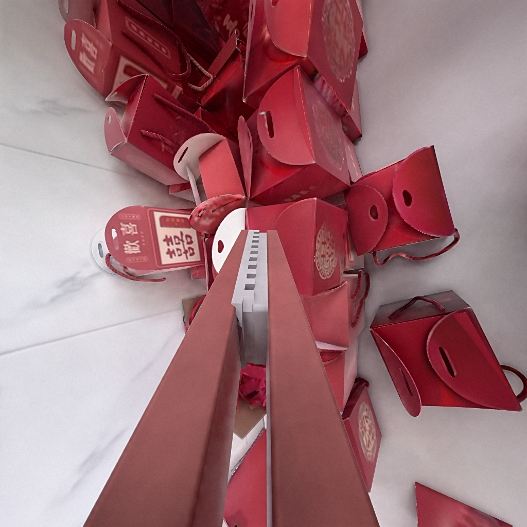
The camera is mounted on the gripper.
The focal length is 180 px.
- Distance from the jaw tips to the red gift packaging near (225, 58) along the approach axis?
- 30.6 cm.
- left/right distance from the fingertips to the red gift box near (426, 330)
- Right by 17.0 cm.
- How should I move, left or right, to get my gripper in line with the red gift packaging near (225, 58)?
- Left.
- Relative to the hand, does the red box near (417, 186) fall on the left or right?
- Right.
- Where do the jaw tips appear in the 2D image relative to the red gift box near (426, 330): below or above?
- Above.
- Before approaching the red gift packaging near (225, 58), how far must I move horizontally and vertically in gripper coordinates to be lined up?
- Left by 5.6 cm and up by 16.0 cm.
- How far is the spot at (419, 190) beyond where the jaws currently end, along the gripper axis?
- 12.2 cm.
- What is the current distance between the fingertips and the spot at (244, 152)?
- 17.7 cm.
